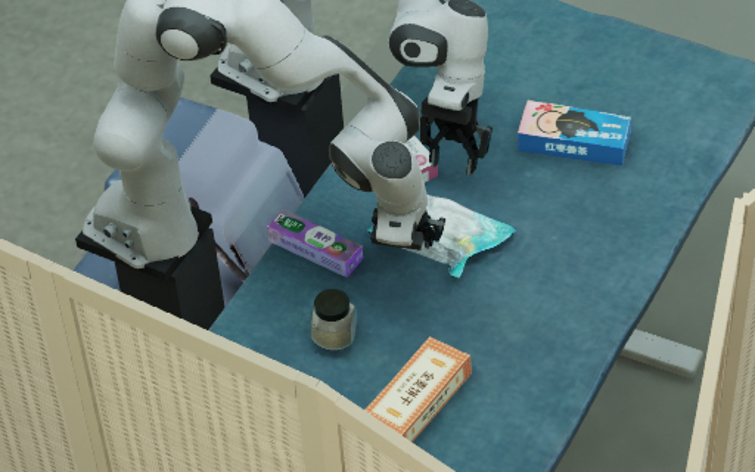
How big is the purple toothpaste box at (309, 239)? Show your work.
Real span: about 19.0 cm
Edge pixels: (271, 222), (359, 263)
Span in the image = sqrt((359 - 271)^2 + (263 - 222)^2) = 97 px
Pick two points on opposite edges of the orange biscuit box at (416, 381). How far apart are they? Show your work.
Real span: about 10.1 cm
Edge pixels: (401, 368), (443, 405)
Span in the image = sqrt((443 - 401)^2 + (405 - 368)^2) = 56 px
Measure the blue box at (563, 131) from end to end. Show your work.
Real span: about 21.2 cm
Edge pixels: (520, 125), (628, 140)
Span in the image = sqrt((628 - 520)^2 + (140 - 125)^2) = 109 px
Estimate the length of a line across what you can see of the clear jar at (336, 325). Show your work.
Real span: about 8.0 cm
Edge pixels: (311, 325), (355, 325)
Span in the image = 355 - 311 = 44 px
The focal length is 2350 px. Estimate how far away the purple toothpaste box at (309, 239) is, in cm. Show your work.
Depth = focal length * real span / span in the image = 2350 * 19.0 / 97 = 460.3 cm
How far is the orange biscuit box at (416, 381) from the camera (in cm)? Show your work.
Depth = focal length * real span / span in the image = 2350 * 10.1 / 56 = 423.8 cm
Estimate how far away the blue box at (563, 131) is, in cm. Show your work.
Depth = focal length * real span / span in the image = 2350 * 21.2 / 109 = 457.1 cm
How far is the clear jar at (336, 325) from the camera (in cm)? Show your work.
Depth = focal length * real span / span in the image = 2350 * 8.0 / 44 = 427.3 cm
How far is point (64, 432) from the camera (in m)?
3.51
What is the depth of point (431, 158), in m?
4.48
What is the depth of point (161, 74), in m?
4.11
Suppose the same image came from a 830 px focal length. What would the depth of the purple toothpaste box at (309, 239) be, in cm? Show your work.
Depth = focal length * real span / span in the image = 830 * 19.0 / 97 = 162.6 cm
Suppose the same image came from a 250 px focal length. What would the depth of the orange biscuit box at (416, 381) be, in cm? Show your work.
Depth = focal length * real span / span in the image = 250 * 10.1 / 56 = 45.1 cm
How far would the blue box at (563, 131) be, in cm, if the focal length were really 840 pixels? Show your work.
Depth = focal length * real span / span in the image = 840 * 21.2 / 109 = 163.4 cm
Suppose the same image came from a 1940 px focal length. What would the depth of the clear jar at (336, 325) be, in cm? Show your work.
Depth = focal length * real span / span in the image = 1940 * 8.0 / 44 = 352.7 cm
